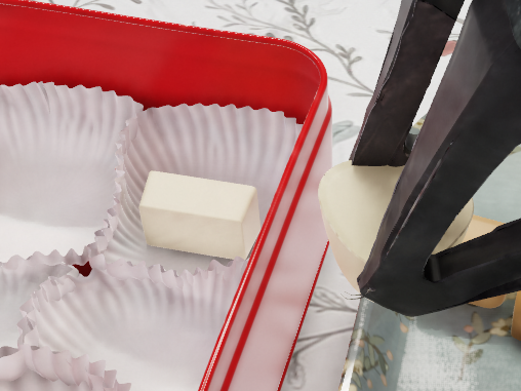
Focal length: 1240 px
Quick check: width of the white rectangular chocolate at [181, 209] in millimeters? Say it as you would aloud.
Twenty-four millimetres.
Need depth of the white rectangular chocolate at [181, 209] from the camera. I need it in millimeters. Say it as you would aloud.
Three hundred seventy-five millimetres.
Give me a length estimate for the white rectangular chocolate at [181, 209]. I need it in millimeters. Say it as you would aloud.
Thirty-eight millimetres.
